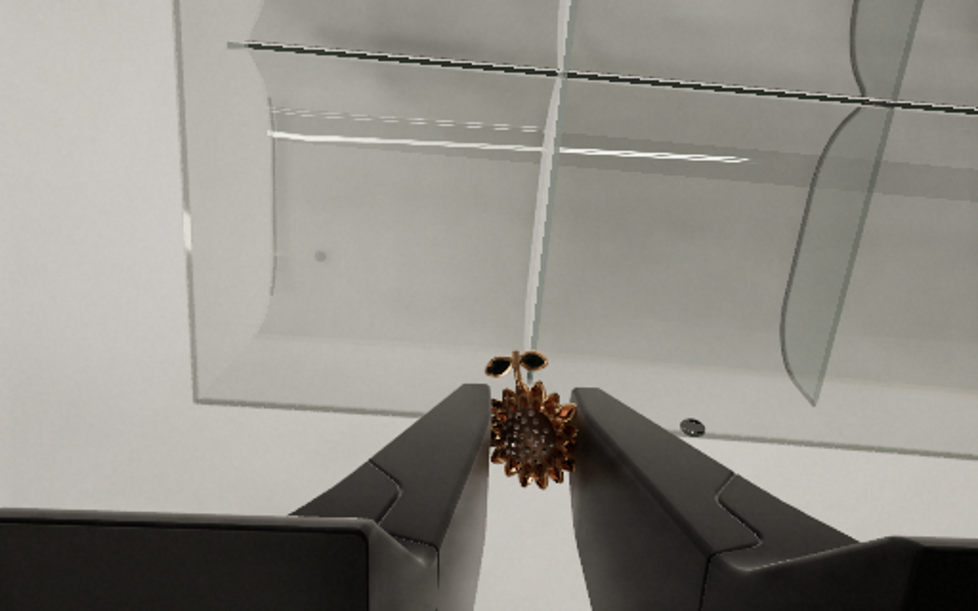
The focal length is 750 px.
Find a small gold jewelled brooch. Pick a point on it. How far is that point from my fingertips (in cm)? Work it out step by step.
Where the fingertips would meet: at (520, 420), depth ≈ 11.2 cm
Small gold jewelled brooch: at (533, 436), depth ≈ 10.2 cm
Forward = object depth - fingertip depth = 10.2 - 11.2 = -1.0 cm
Right of the fingertips ≈ 0.1 cm
Down from the fingertips ≈ 0.1 cm
Distance = √(forward² + right² + down²) = √((-1.0)² + 0.1² + 0.1²) = 1.0 cm
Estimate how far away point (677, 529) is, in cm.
6.6
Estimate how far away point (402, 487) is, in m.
0.070
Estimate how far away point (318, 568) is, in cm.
3.6
